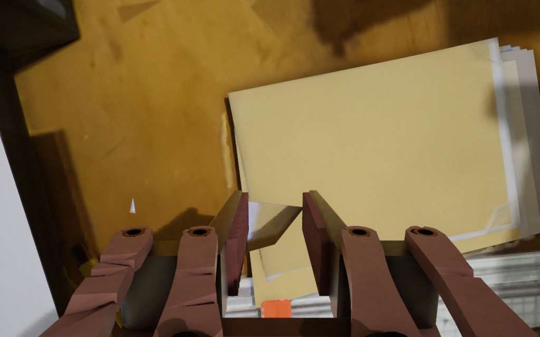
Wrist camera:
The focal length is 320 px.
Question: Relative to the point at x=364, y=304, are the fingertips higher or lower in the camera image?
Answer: Higher.

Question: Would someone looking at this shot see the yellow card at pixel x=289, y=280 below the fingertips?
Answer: Yes.

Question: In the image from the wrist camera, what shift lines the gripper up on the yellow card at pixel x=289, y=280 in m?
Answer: 0.013 m to the right; 0.088 m down.

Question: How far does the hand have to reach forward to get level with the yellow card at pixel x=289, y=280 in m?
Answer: 0.088 m.

